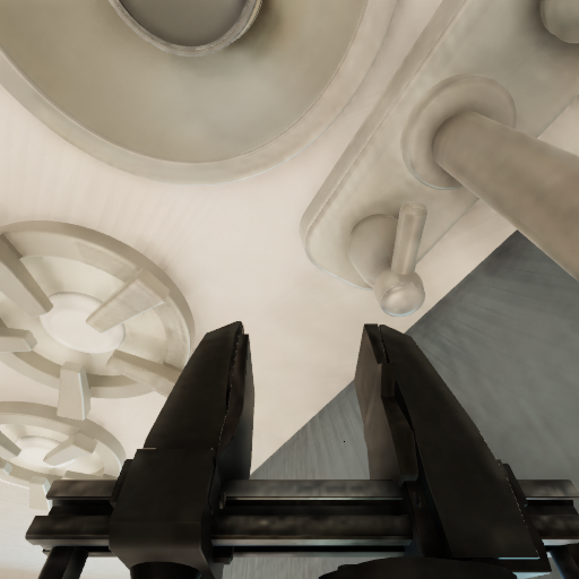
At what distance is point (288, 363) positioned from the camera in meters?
0.23

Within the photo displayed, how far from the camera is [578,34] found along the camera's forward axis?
99 millimetres

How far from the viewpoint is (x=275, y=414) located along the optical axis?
262mm

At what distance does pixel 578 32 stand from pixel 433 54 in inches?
1.54

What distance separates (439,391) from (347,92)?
4.53 inches

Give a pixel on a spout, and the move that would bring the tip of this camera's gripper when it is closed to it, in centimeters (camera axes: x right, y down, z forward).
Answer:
[513, 165], offset (4.9, -4.8, -1.8)

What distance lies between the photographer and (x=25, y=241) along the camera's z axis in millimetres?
161

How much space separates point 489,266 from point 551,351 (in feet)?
0.19

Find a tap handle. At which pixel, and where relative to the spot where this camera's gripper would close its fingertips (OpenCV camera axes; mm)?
[389,249], offset (33, -34, 29)

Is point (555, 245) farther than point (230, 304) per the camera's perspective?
No

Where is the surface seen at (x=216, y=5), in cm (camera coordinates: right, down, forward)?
(-2.9, -11.5, 13.6)

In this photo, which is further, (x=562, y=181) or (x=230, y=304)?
(x=230, y=304)

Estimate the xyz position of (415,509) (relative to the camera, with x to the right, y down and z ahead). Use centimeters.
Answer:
(2.2, 3.8, 5.9)

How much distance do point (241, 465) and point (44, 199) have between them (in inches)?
6.30

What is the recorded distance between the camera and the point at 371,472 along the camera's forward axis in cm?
8.1

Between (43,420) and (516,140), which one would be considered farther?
(43,420)

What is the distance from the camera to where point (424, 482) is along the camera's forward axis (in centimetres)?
6.0

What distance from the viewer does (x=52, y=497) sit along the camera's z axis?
0.206 ft

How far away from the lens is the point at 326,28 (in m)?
0.14
